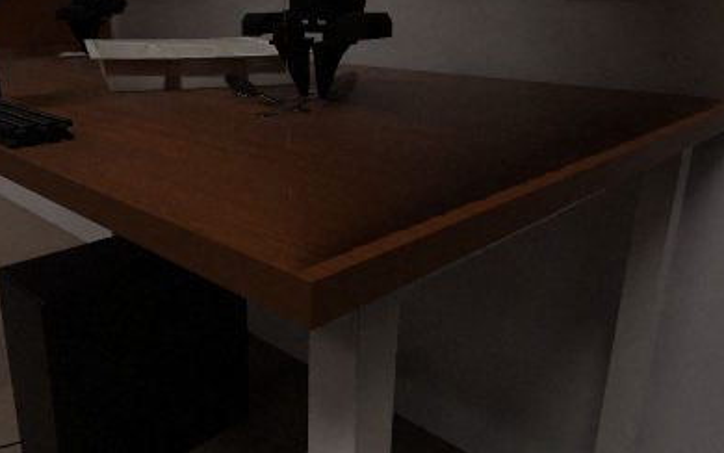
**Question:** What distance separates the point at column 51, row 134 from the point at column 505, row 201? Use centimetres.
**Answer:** Looks like 40.4 centimetres.

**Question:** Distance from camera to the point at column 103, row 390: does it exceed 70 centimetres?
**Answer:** Yes

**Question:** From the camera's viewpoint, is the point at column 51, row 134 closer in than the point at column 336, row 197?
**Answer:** No

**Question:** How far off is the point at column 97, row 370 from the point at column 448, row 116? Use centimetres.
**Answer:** Roughly 72.7 centimetres.

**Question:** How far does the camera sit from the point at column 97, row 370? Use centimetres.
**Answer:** About 105.6 centimetres from the camera.

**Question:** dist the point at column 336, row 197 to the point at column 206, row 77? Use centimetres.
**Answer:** That's roughly 55.8 centimetres.

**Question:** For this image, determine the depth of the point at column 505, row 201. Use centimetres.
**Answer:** It's roughly 44.3 centimetres from the lens.

